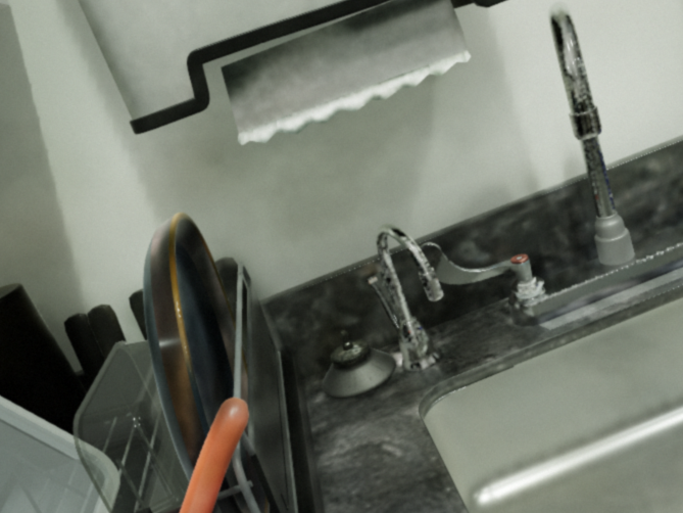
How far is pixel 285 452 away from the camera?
0.52 meters

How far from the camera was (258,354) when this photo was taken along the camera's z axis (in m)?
0.55

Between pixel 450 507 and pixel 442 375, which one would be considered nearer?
pixel 450 507

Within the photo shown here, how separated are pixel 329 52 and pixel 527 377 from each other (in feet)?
1.21

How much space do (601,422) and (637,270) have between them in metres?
0.16

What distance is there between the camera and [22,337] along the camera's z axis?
0.65m

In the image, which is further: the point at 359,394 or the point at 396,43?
the point at 359,394

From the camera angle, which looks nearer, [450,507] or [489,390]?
[450,507]

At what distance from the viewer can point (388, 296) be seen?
2.440ft

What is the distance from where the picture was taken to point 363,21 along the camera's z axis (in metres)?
0.56

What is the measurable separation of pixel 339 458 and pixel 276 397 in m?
0.10

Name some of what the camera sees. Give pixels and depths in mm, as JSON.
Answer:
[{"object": "faucet handle", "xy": [437, 262], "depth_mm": 732}, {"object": "paper towel", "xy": [389, 65], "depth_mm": 577}, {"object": "faucet spout", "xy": [577, 91], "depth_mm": 554}]

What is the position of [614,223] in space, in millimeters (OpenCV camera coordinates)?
(279, -34, 717)

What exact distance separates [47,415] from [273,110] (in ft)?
1.16

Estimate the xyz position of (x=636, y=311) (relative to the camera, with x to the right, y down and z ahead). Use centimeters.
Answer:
(29.3, 5.4, 69.4)

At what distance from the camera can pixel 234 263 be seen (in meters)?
0.70

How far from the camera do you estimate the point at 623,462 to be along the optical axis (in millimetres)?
701

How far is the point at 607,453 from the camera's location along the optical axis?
28.14 inches
